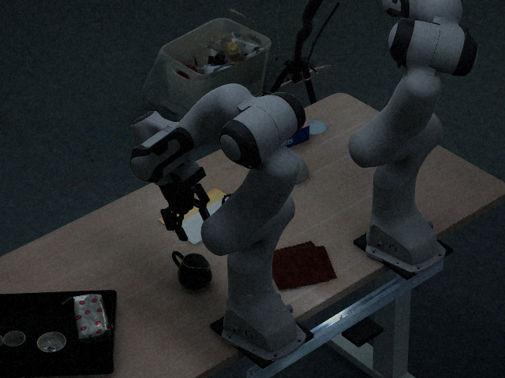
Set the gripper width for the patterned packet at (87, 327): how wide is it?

8 centimeters

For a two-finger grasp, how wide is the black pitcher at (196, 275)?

roughly 9 centimeters

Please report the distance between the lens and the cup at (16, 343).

About 440 centimeters from the camera.

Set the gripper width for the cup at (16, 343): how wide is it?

About 6 centimeters.

